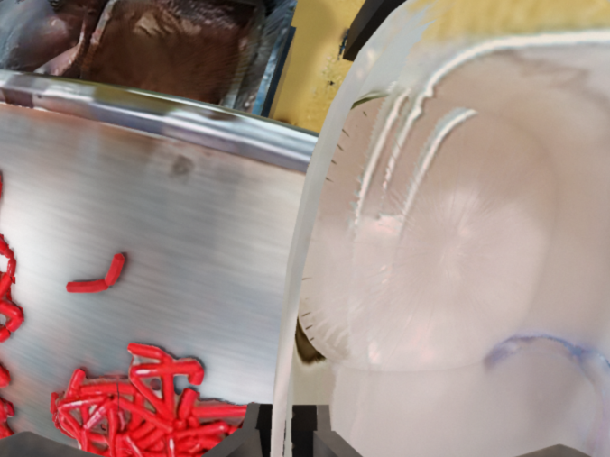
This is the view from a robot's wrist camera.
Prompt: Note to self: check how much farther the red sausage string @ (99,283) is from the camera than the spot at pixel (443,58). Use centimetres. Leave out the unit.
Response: 22.5

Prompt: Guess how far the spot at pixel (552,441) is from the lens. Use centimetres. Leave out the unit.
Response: 19.7

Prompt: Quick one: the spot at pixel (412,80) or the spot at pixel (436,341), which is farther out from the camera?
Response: spot at pixel (436,341)

